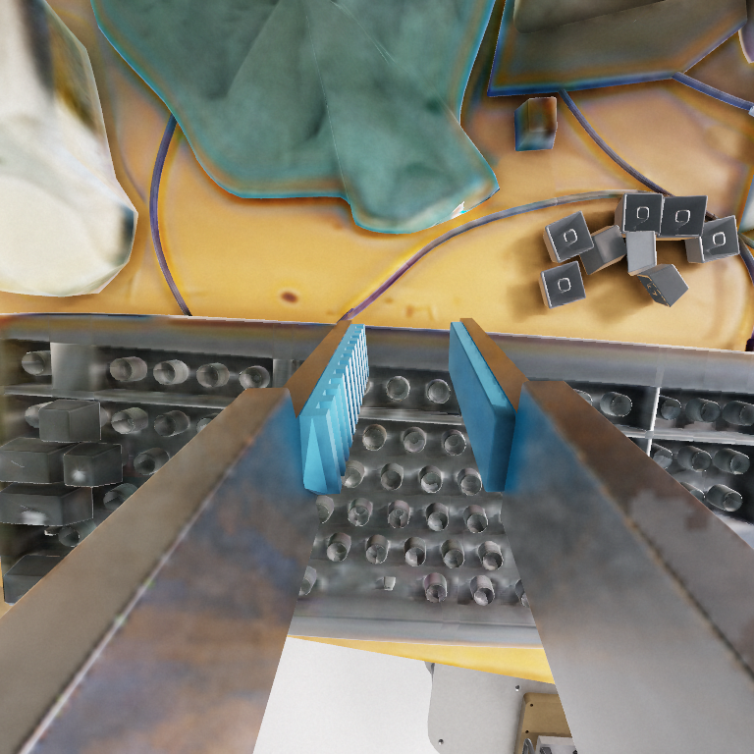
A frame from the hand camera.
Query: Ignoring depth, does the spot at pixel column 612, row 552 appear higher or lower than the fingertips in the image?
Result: Lower.
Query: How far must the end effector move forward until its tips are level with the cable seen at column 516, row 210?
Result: ~7.8 cm.
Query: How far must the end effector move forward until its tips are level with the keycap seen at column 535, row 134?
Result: ~8.3 cm.
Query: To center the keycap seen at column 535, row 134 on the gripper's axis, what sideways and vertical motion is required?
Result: 5.9 cm to the right, 7.0 cm up.
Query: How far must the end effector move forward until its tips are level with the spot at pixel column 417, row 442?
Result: ~3.1 cm.
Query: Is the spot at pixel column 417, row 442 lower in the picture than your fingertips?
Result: Yes.
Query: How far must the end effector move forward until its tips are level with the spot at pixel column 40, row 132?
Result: ~5.8 cm.
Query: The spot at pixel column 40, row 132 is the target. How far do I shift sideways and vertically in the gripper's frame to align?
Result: 13.4 cm to the left, 6.3 cm up.
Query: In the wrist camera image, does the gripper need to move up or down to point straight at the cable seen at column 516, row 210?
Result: Up.
